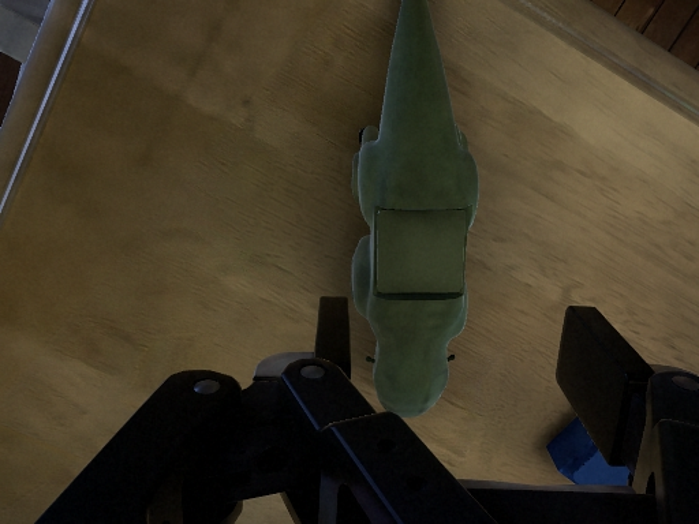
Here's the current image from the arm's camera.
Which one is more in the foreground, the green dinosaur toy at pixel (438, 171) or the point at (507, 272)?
the green dinosaur toy at pixel (438, 171)
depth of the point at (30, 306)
about 11.4 inches
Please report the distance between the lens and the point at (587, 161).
about 10.7 inches
